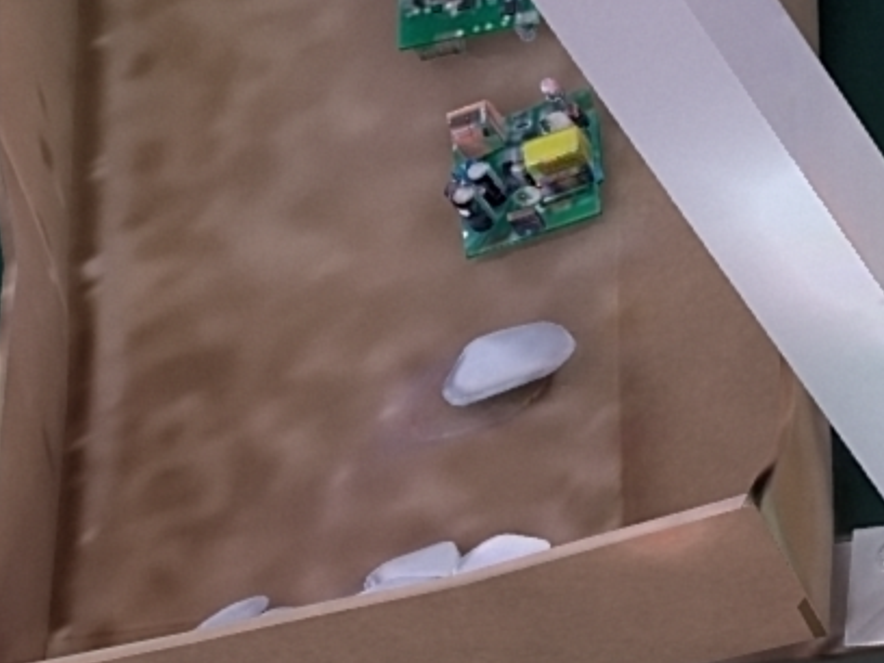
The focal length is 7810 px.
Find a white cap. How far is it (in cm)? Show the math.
Location: (505, 369)
Edges: (444, 381), (569, 335)
Span in the image = √((569 - 444)² + (381 - 335)²) = 133 px
True span ≈ 4.0 cm
Distance = focal length · true span / span in the image = 7810 · 4.0 / 133 = 234.9 cm
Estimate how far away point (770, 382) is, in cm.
224.0
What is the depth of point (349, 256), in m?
2.331
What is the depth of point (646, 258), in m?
2.286
